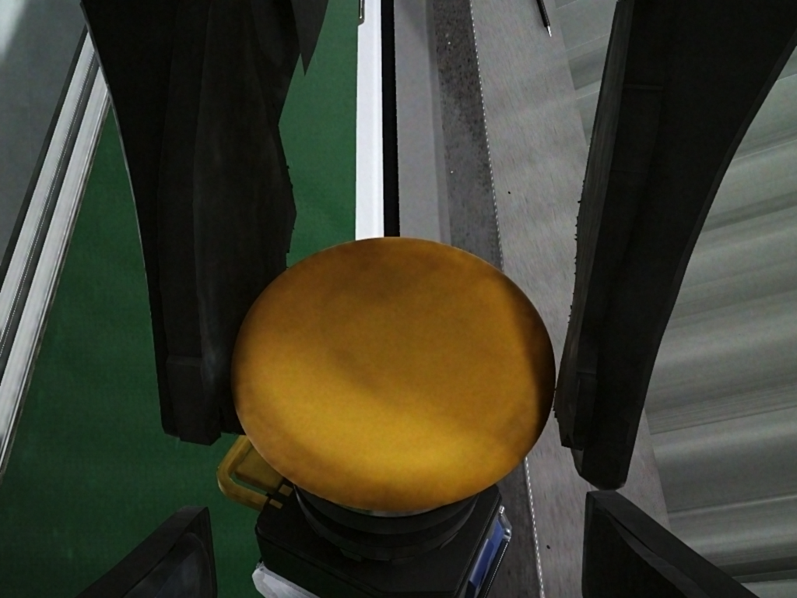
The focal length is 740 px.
sideways move to the spot at (x=142, y=360): 71 mm to the left
side shift to align with the spot at (x=4, y=365): 96 mm to the left
lateral move to align with the spot at (x=35, y=454): 81 mm to the left
remaining fingertip advance to the spot at (x=142, y=360): 89 mm
distance from camera to the spot at (x=35, y=454): 163 mm
